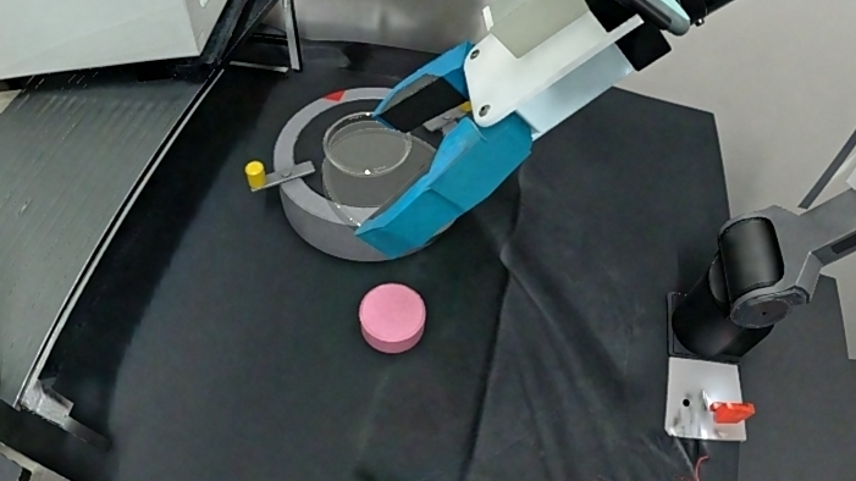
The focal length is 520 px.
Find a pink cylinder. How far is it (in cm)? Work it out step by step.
Pixel: (397, 330)
Edges: (392, 284), (392, 352)
Apparent size = 352 − 284 = 68 px
Actual size ≈ 6.6 cm
Depth = focal length × actual size / apparent size = 520 × 6.6 / 68 = 50.5 cm
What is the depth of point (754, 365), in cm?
48.6
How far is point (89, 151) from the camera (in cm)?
43.6
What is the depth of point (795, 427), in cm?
43.4
